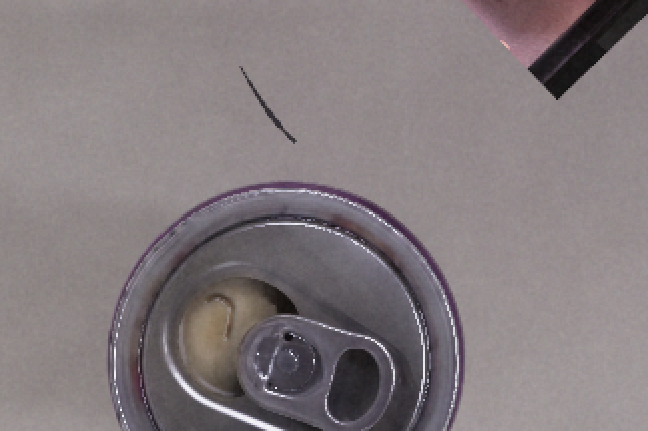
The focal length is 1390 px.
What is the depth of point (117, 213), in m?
0.366
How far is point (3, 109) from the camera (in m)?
0.366
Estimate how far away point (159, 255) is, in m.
0.211
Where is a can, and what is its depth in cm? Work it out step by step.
Location: (271, 429)
Edges: (106, 359), (464, 359)
Span in the image = 464 - 106 = 358 px
True span ≈ 5.4 cm
Depth = focal length · true span / span in the image = 1390 · 5.4 / 358 = 21.0 cm
